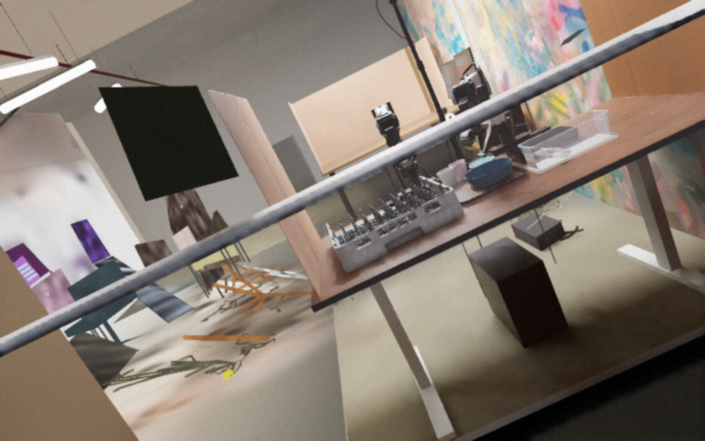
depth from camera for the spot at pixel column 700, row 338
Reply in plain English.
The distance from the camera to the spot at pixel column 700, row 338 is 5.2 feet.
which of the spot at pixel column 509, row 94 and the spot at pixel column 572, row 406 does the camera see from farther away
Reply in plain English.
Measured from the camera, the farther of the spot at pixel column 509, row 94 and the spot at pixel column 572, row 406 is the spot at pixel column 572, row 406.
Report the depth value at the spot at pixel column 680, row 353. Reply in plain English.
In this image, the depth of the spot at pixel column 680, row 353 is roughly 5.3 feet.
What is the distance between the camera and the spot at pixel column 690, row 367? Reply in plain English.
The distance between the camera and the spot at pixel column 690, row 367 comes out to 5.1 feet.
